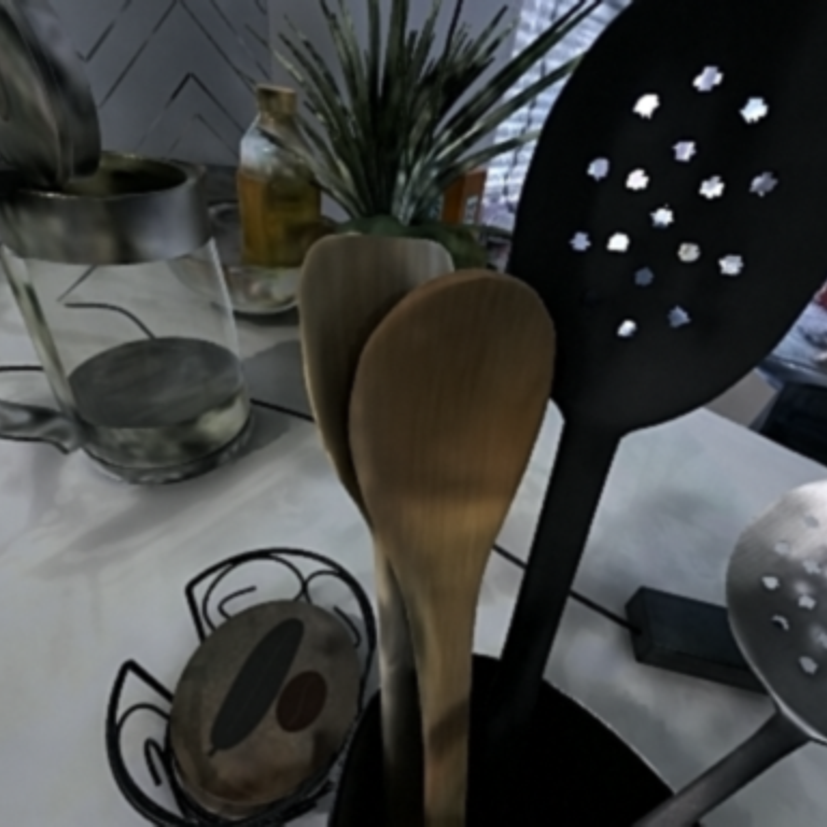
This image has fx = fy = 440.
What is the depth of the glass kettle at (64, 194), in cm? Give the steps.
Real span: about 27.2 cm
Opposite edges: (64, 30), (64, 454)
Span in pixels = 454 - 30 = 424 px
Distance = focal length * real span / span in pixels = 440 * 27.2 / 424 = 28.2 cm
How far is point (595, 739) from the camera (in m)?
0.157
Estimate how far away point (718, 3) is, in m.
0.095
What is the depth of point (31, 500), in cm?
35.5
